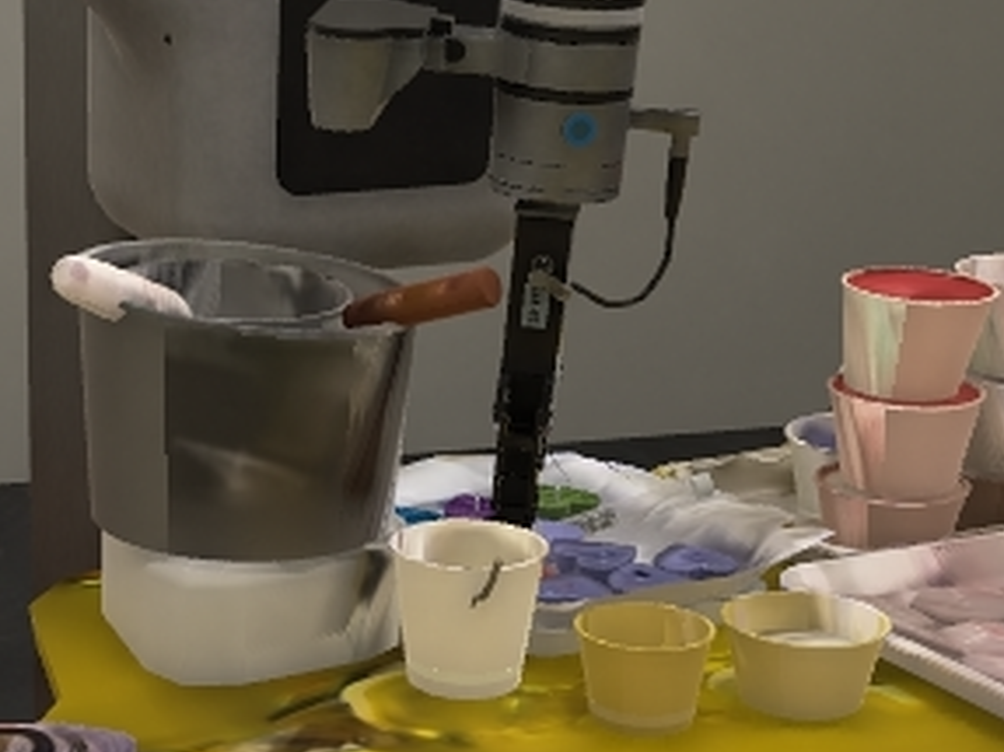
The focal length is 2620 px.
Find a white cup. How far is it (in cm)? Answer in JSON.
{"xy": [449, 571], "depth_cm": 105.7}
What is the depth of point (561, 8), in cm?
105.0
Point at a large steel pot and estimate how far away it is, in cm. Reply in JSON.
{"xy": [166, 417], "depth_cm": 106.7}
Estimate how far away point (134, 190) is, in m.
1.364
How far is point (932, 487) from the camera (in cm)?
121.1
